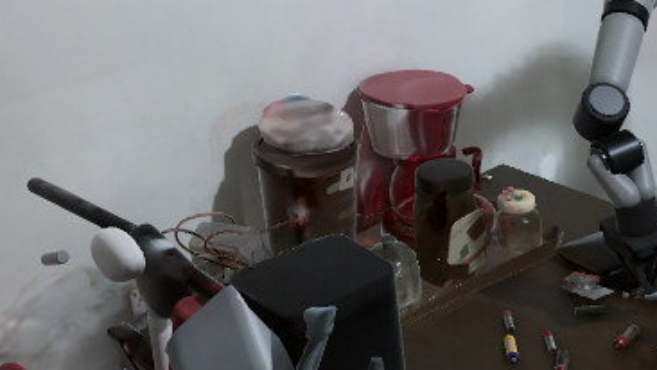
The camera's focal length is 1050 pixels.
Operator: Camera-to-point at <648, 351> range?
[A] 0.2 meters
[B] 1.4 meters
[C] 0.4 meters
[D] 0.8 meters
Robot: [B] 1.4 meters
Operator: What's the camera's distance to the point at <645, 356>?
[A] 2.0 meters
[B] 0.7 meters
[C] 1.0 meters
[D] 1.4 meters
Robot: [D] 1.4 meters
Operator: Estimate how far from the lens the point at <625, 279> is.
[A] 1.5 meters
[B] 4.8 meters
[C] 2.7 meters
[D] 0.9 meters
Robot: [A] 1.5 meters
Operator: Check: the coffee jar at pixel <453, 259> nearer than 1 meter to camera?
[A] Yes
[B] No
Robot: [B] No
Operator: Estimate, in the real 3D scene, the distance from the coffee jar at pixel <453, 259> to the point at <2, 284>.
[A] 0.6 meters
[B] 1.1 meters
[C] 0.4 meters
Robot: [A] 0.6 meters
